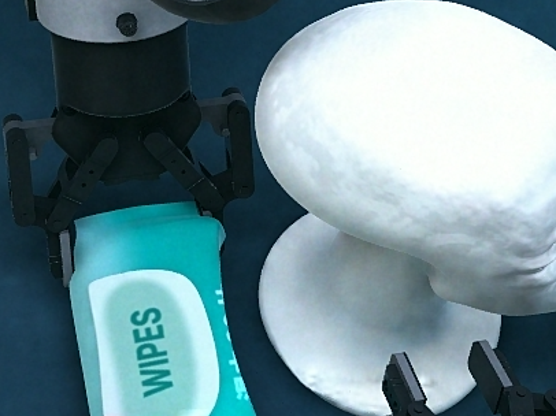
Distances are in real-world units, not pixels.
dist the spot at pixel (x=121, y=88) to the spot at pixel (x=66, y=205) - 0.09 meters
distance from camera to the spot at pixel (x=121, y=88) - 1.40 meters
estimated depth of the spot at pixel (x=137, y=253) - 1.46 meters
the spot at pixel (x=463, y=271) camera distance - 1.34 meters
camera-to-spot at pixel (x=66, y=205) distance - 1.46 meters
distance camera to the spot at pixel (x=139, y=396) - 1.43 meters
